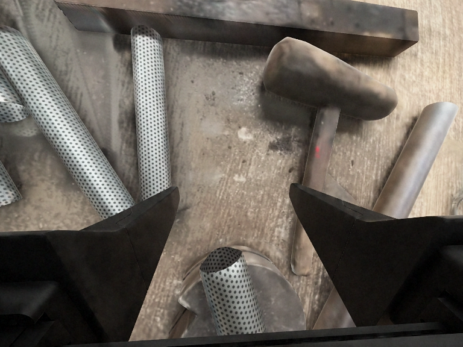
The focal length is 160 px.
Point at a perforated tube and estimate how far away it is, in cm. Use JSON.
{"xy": [52, 119], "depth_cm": 18.8}
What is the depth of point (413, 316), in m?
0.049
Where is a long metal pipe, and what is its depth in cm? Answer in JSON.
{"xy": [410, 159], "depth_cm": 28.3}
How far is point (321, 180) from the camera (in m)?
0.260
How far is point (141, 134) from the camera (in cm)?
20.7
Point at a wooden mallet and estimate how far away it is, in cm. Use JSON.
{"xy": [331, 88], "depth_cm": 23.2}
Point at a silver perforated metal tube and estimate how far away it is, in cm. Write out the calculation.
Position in the image: (224, 293)
Edge pixels: (207, 300), (253, 286)
Span in the image = √((253 − 207)² + (300 − 286)²) = 48 px
Physical span ≈ 4.8 cm
Depth = focal length × physical span / span in the image = 160 × 4.8 / 48 = 16.0 cm
